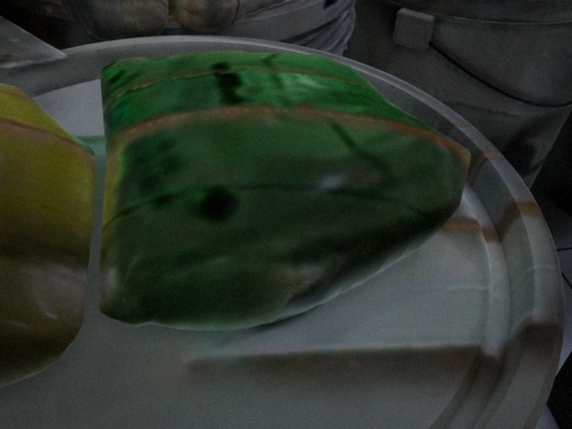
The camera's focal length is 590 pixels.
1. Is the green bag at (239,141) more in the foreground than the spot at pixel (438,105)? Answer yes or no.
yes
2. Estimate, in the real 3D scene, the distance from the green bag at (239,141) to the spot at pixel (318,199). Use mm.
33 mm
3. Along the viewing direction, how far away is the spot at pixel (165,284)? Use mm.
168 mm
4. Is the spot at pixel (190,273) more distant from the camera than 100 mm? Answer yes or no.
yes
